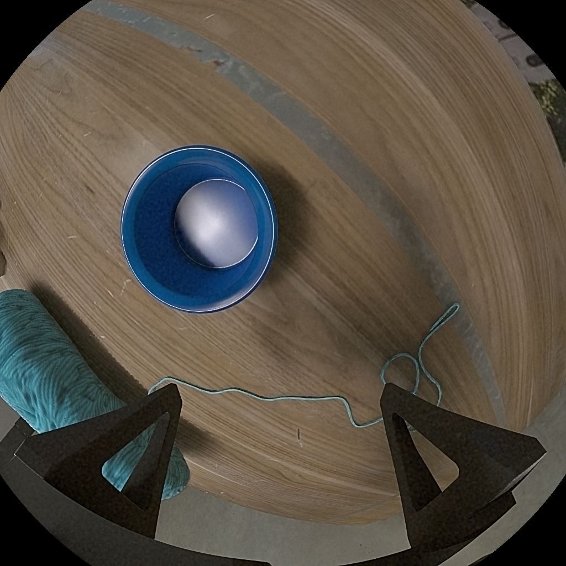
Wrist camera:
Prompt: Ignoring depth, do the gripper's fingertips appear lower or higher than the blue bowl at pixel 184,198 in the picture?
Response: Lower

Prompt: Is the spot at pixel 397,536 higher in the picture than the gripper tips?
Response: No

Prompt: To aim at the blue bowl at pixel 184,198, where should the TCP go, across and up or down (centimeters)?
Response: 6.2 centimeters to the left and 9.1 centimeters up

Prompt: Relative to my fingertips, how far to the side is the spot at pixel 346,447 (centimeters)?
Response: 7.6 centimeters to the right

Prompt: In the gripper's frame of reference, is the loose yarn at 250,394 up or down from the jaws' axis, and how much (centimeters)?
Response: 6.8 centimeters down

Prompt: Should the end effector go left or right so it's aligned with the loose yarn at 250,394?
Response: Left

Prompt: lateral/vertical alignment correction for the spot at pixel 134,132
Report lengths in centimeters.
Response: 10.5 centimeters to the left and 14.6 centimeters up

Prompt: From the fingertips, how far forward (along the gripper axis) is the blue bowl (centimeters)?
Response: Around 6.8 centimeters

